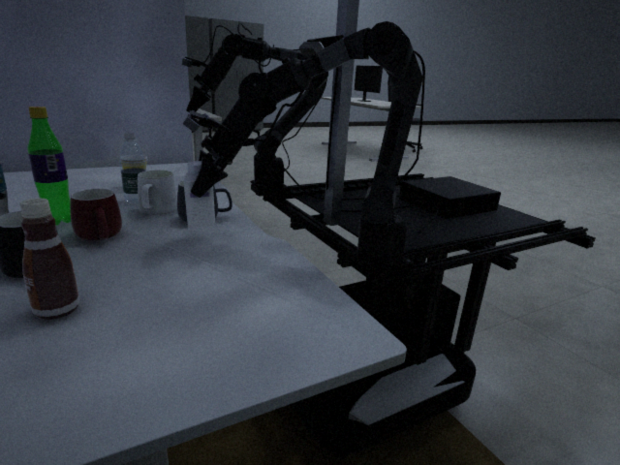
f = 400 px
When the white cup at (152, 189) and the brown coffee bottle at (39, 266) are compared by distance to the camera, the closer is the brown coffee bottle.
Compared with the red mug at (93, 212), point (343, 395) is farther from the lens by 0.4 metres.
Out of point (320, 79) and the water bottle at (128, 162), the one further from the camera is point (320, 79).
Between point (187, 443) and point (3, 382), the one closer to the camera is point (3, 382).
Measured from the camera, the farther of point (98, 40) and point (588, 368) is point (588, 368).
From the look of it, point (253, 421) is 1.3 metres from the camera.
